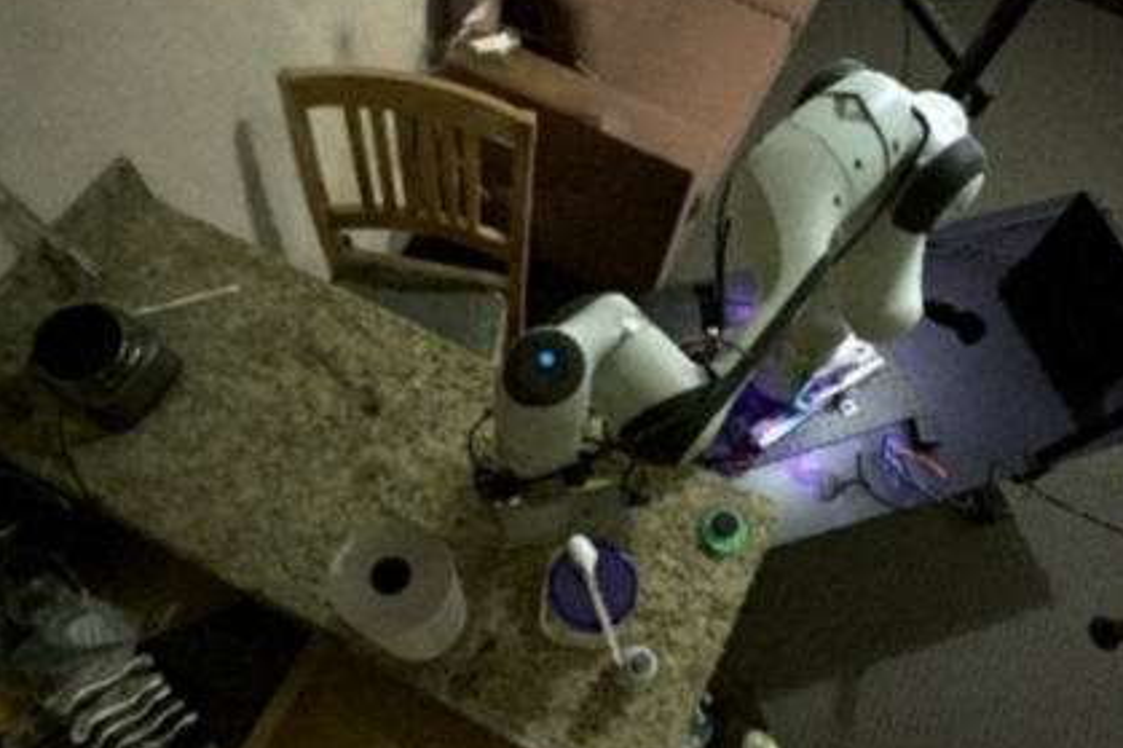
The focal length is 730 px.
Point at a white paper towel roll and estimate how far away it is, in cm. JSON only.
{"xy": [395, 580], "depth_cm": 89.5}
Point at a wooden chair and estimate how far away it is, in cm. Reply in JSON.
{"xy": [438, 298], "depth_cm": 161.3}
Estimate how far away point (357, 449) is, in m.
1.135
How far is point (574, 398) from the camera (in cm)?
60.3
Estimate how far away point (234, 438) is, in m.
1.129
